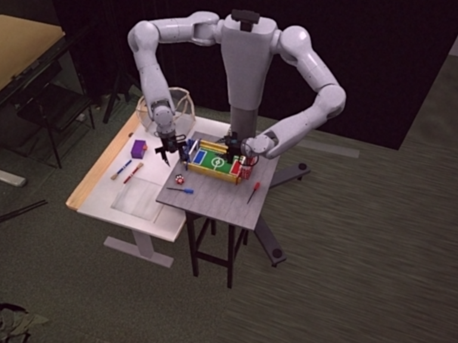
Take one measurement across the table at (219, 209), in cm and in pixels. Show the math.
True span ≈ 45.1 cm
Opposite edges: (161, 189), (256, 222)
Apparent span = √((256 - 161)² + (222 - 189)²) = 101 px
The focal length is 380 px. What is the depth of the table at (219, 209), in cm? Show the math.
Depth = focal length × true span / apparent span = 380 × 45.1 / 101 = 169.7 cm
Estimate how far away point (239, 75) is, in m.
1.706
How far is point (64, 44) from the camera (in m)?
2.662
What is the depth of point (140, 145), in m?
2.044
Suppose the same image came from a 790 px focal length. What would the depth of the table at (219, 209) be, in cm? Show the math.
Depth = focal length × true span / apparent span = 790 × 45.1 / 101 = 352.8 cm
